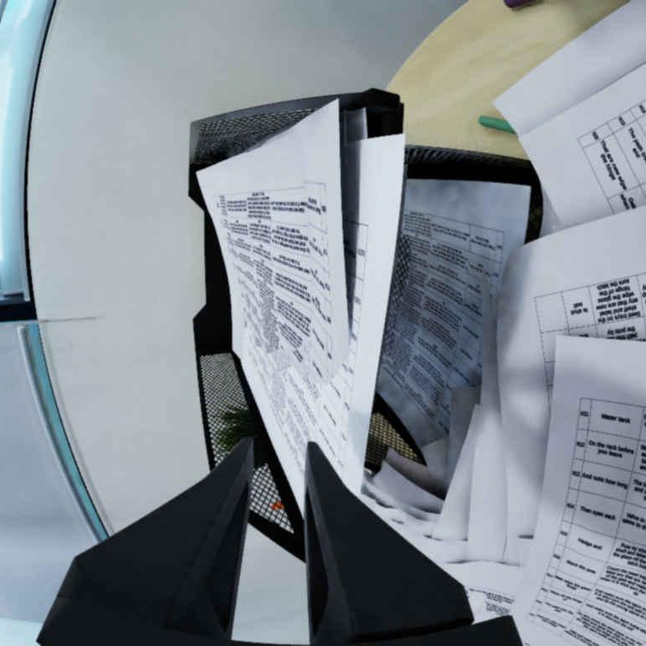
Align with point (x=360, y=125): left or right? Right, that's it.
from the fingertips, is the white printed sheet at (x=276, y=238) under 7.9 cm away No
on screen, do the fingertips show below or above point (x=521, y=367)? In the photo, the fingertips are below point (x=521, y=367).
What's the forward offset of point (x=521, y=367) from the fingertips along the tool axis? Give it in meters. About 0.048 m.
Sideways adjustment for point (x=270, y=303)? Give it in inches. That's 0.5 in left.
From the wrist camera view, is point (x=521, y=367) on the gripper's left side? No
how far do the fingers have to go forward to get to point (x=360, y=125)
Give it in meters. Looks like 0.029 m.
